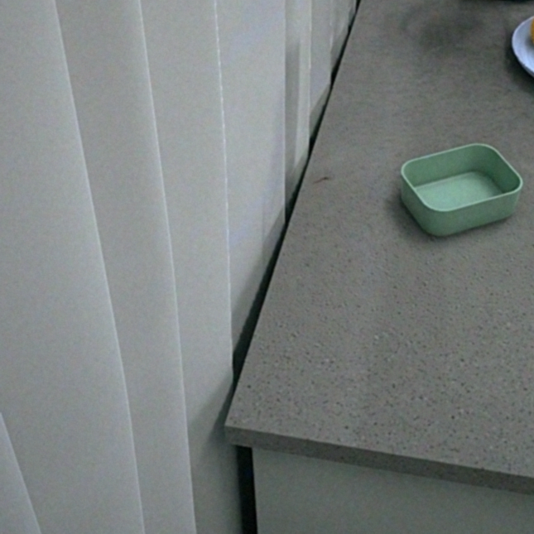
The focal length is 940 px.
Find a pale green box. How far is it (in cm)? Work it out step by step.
Pixel: (462, 172)
Edge pixels: (405, 204), (516, 172)
Size in pixels = √((516 - 405)² + (204 - 172)²) = 116 px
Physical size ≈ 13.9 cm
Depth = focal length · physical size / size in pixels = 940 · 13.9 / 116 = 112.6 cm
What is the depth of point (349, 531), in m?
1.029
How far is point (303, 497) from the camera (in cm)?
100.2
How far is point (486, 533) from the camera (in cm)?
98.0
